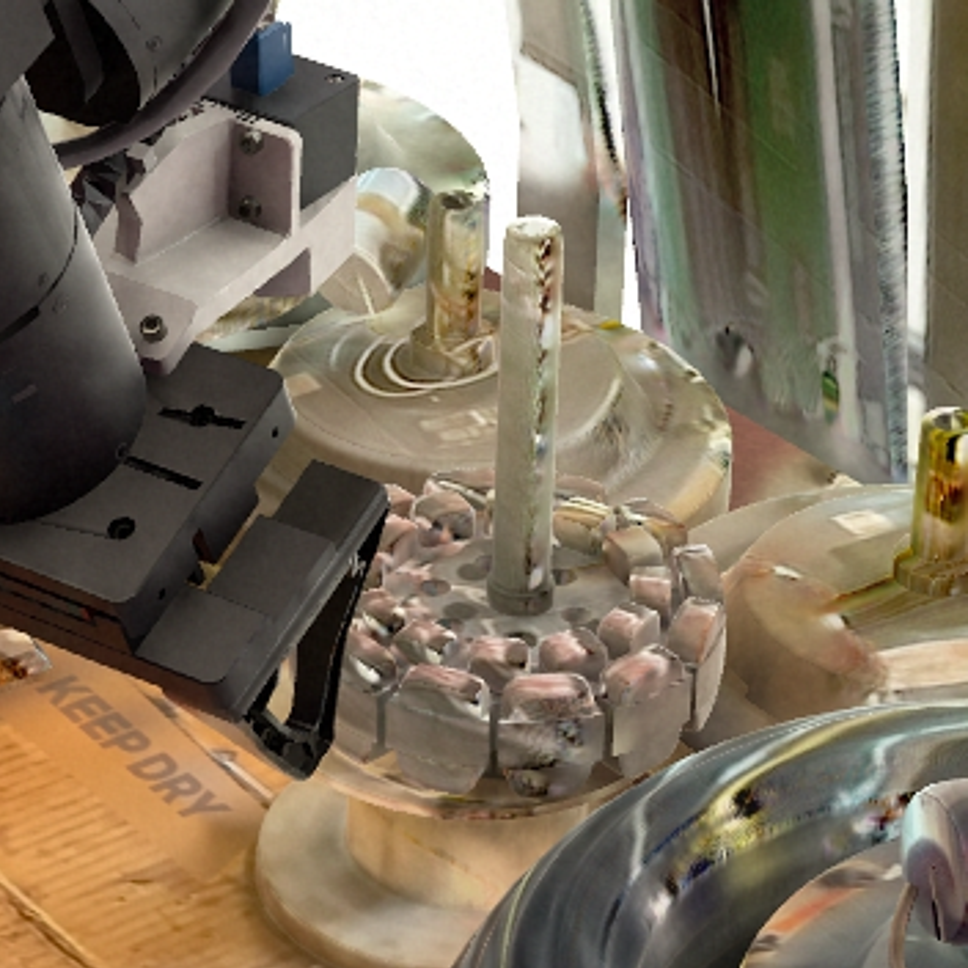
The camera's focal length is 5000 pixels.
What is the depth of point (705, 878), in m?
1.33
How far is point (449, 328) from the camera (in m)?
1.64
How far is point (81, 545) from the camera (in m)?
1.02
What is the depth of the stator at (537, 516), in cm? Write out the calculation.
Physical size ≈ 9.4 cm
Edges: (424, 487), (714, 561)
Apparent size = sqrt((714 - 424)^2 + (561 - 487)^2) = 299 px
Distance = focal length * physical size / apparent size = 5000 * 9.4 / 299 = 157.2 cm
